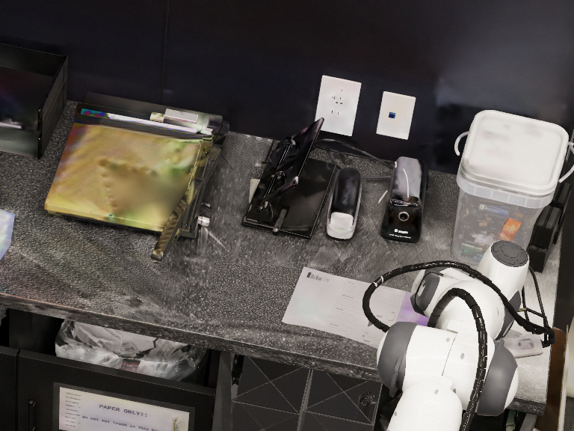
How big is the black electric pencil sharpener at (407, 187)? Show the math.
Actual span ≈ 18.3 cm
Edges: (399, 241), (413, 158)
Span in the image = sqrt((413 - 399)^2 + (241 - 158)^2) = 84 px
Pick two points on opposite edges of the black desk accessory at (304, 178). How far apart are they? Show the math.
Actual span ≈ 15.7 cm
Edges: (261, 163), (330, 188)
Span in the image = sqrt((330 - 261)^2 + (188 - 163)^2) = 73 px
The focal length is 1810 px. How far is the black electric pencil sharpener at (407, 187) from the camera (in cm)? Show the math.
Depth = focal length * actual span / span in the image = 1810 * 18.3 / 84 = 394.3 cm
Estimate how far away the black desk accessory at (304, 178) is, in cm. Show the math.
Depth = focal length * actual span / span in the image = 1810 * 15.7 / 73 = 389.3 cm
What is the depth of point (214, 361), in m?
3.564
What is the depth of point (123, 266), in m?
3.587
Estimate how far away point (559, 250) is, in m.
3.755
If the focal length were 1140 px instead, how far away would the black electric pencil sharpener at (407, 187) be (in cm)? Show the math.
Depth = focal length * actual span / span in the image = 1140 * 18.3 / 84 = 248.4 cm
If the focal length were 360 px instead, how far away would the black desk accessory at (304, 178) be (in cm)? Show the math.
Depth = focal length * actual span / span in the image = 360 * 15.7 / 73 = 77.4 cm
